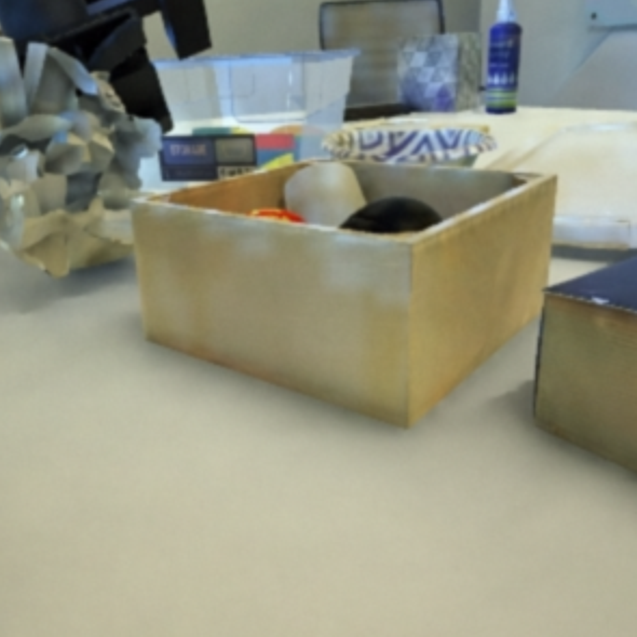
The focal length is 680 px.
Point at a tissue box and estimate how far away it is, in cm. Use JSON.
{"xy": [424, 63], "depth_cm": 119.6}
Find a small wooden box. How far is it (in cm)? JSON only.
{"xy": [426, 309], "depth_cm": 21.8}
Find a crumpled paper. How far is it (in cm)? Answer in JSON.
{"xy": [55, 145], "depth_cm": 34.0}
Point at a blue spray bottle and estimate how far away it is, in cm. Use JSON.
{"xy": [506, 57], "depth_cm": 110.6}
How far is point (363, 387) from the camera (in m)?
0.229
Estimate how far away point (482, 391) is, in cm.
24.5
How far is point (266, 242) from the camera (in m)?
0.240
